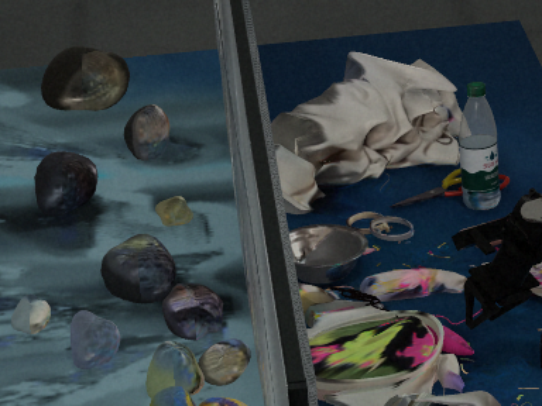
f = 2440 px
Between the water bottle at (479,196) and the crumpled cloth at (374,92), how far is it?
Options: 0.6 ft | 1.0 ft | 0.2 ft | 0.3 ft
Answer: 1.0 ft
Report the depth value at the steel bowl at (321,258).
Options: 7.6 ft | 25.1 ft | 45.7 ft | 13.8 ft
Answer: 13.8 ft
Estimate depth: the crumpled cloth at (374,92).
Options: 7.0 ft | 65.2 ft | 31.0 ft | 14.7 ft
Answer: 14.7 ft
